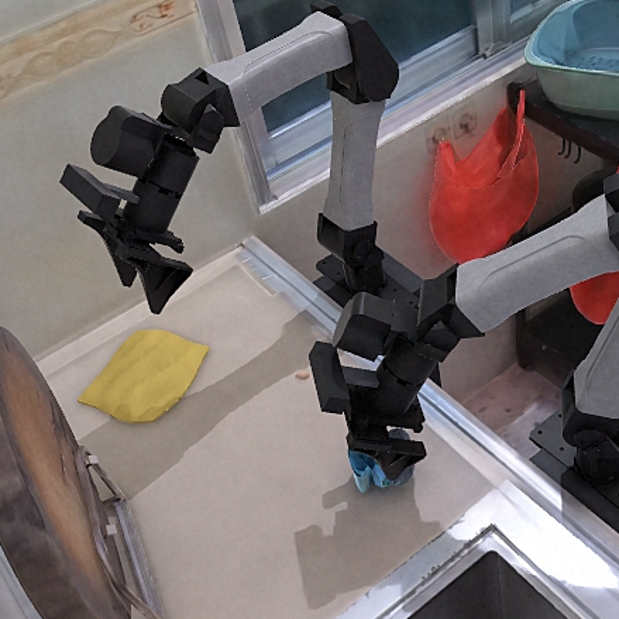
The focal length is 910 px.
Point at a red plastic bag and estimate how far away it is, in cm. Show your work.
Location: (460, 203)
Endpoints: (431, 190), (538, 167)
Size in pixels = √((538 − 431)² + (190 − 167)²) = 109 px
Physical size ≈ 21.6 cm
Distance = focal length × physical size / size in pixels = 910 × 21.6 / 109 = 180.3 cm
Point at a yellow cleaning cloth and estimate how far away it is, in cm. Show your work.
Location: (160, 375)
Endpoints: (114, 417), (179, 337)
Size in pixels = √((179 − 114)² + (417 − 337)²) = 103 px
Physical size ≈ 16.2 cm
Distance = focal length × physical size / size in pixels = 910 × 16.2 / 103 = 143.1 cm
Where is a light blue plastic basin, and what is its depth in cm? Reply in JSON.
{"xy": [605, 62], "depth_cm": 182.0}
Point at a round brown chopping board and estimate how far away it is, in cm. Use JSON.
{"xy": [3, 427], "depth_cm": 83.2}
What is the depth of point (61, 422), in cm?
112.0
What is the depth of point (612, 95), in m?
1.668
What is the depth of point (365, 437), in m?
1.054
